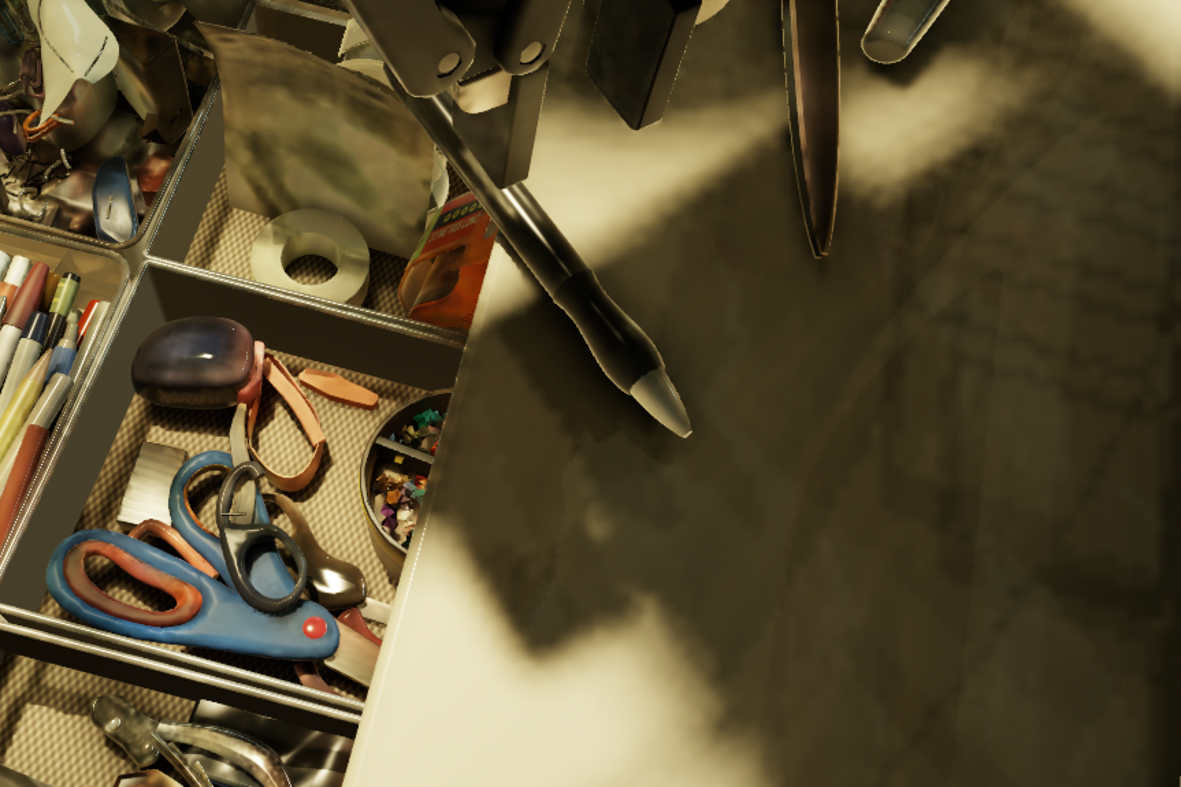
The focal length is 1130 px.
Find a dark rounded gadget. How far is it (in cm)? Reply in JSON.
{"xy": [159, 366], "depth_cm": 45.9}
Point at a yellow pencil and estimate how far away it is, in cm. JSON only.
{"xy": [4, 429], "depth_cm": 43.3}
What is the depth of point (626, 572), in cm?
26.2
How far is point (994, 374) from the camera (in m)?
0.294
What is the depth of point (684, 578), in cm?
26.3
